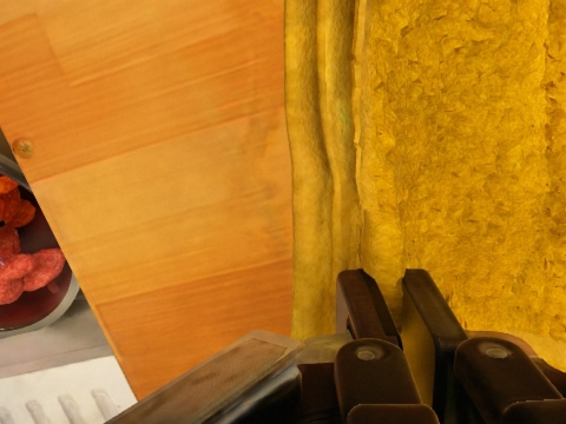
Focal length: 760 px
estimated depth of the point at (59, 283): 41.0 centimetres
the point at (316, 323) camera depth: 18.6 centimetres
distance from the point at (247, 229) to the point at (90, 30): 9.5 centimetres
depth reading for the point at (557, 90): 24.3 centimetres
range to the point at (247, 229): 29.9 centimetres
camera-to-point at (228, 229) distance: 30.0 centimetres
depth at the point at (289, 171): 28.6 centimetres
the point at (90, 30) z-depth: 27.6 centimetres
